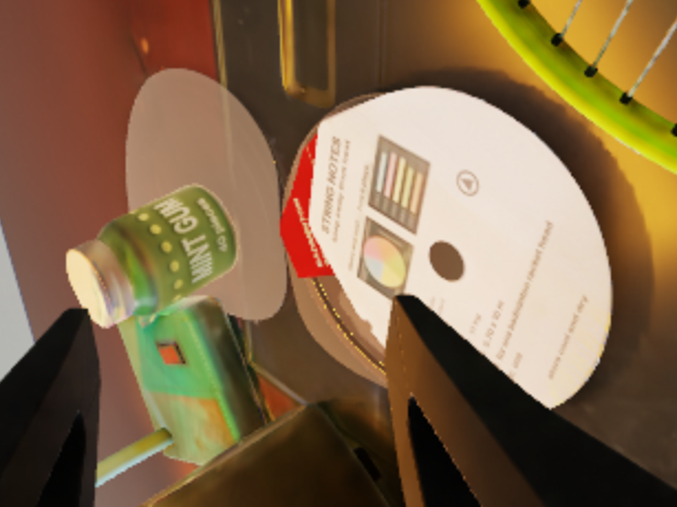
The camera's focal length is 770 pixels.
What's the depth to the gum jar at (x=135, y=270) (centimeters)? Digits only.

33.7

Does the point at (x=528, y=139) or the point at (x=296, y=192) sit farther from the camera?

point at (x=296, y=192)

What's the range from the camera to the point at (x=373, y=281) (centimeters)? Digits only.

29.8

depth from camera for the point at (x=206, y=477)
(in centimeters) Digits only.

31.0

